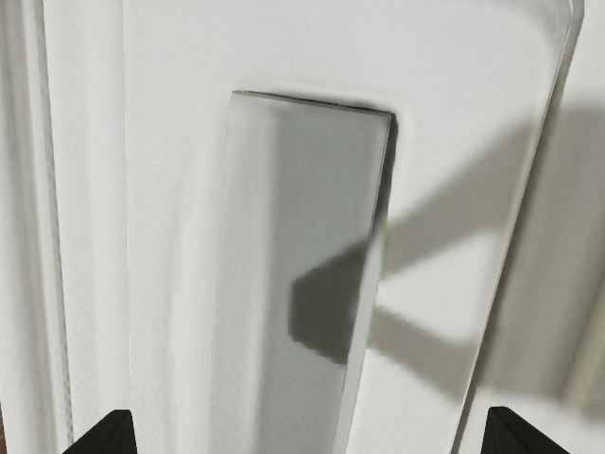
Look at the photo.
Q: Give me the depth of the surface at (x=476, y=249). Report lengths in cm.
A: 13.0 centimetres
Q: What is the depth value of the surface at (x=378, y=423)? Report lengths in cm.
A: 15.4 centimetres
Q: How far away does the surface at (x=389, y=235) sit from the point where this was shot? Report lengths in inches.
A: 5.2 inches
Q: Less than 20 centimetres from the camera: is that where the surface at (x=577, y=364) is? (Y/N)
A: Y
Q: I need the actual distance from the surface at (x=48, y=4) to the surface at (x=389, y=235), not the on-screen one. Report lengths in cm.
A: 8.4 centimetres
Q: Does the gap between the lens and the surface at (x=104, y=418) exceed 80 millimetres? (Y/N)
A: Y
